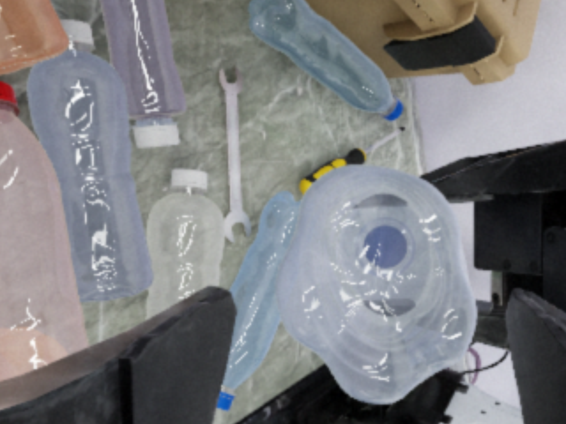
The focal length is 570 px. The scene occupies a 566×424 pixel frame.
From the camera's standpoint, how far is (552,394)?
105 mm

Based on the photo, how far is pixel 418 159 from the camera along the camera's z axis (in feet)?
2.751

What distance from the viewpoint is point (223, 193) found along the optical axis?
59.7 centimetres

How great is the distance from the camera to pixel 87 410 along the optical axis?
9.1 centimetres

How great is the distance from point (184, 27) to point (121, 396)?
1.692ft

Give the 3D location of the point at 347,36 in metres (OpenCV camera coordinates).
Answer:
(0.076, -0.197, 0.661)

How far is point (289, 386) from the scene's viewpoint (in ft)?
2.132

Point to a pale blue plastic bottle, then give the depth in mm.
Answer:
(390, 297), 130 mm

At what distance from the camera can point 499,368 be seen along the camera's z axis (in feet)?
2.960

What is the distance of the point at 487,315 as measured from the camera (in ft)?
0.775

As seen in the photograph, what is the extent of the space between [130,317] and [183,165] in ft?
0.482

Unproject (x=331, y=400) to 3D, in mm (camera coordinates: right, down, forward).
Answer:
(57, 220, 652)

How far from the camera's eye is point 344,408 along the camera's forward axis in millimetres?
646
